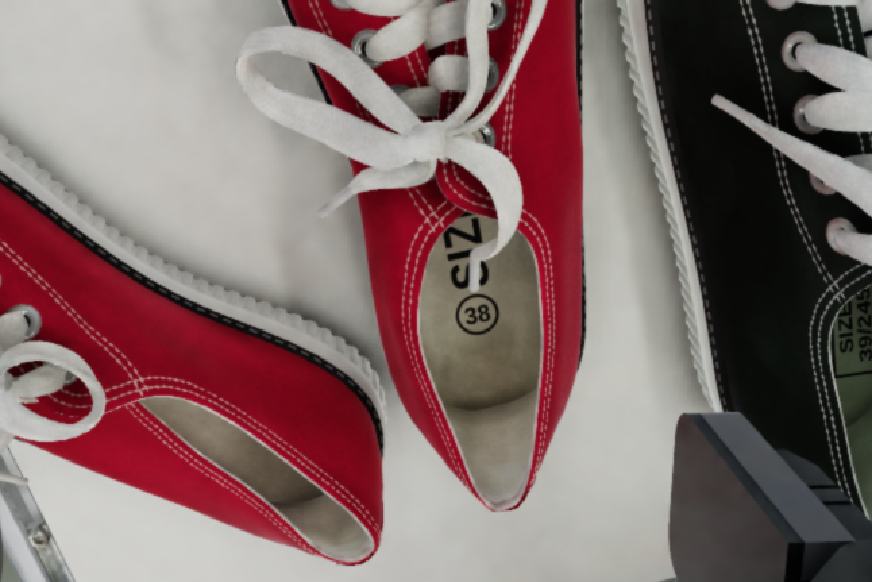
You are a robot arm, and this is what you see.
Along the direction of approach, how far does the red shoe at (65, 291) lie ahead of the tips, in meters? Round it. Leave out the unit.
0.17
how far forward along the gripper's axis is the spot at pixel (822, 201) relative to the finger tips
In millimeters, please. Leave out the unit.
151
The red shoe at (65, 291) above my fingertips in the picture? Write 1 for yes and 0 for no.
1
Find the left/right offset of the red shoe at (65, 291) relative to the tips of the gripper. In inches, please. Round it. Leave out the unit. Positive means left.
3
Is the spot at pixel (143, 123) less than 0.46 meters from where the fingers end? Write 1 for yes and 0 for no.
1
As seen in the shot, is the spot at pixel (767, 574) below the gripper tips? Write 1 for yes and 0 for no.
1
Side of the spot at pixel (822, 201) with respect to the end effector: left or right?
right
